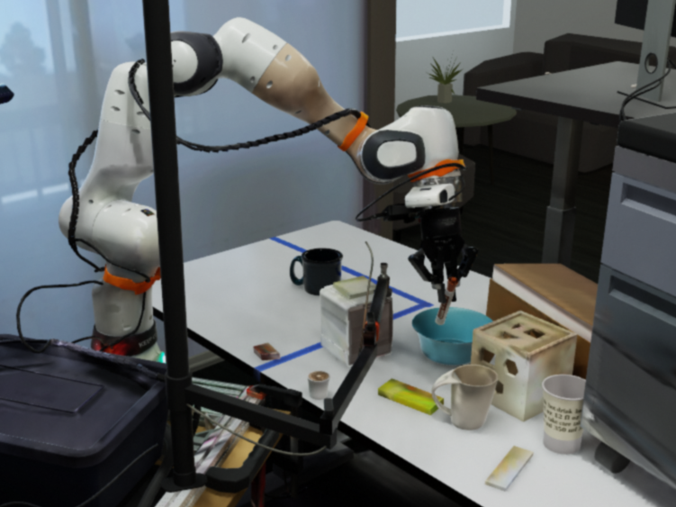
Input: Compared with the wooden shape sorter box at (x=510, y=363), is the dark mug at (x=325, y=268) farther from the camera? (Y/N)
Output: Y
Input: What's the depth to the yellow block at (x=392, y=393)?
Output: about 6 feet
Input: Which is closest to the camera between the spot at pixel (x=528, y=269) and the spot at pixel (x=609, y=492)?
Output: the spot at pixel (x=609, y=492)
Input: distance from camera to the spot at pixel (x=592, y=470)?
Output: about 5 feet
Input: please estimate depth for the spot at pixel (x=213, y=256)
Output: about 8 feet
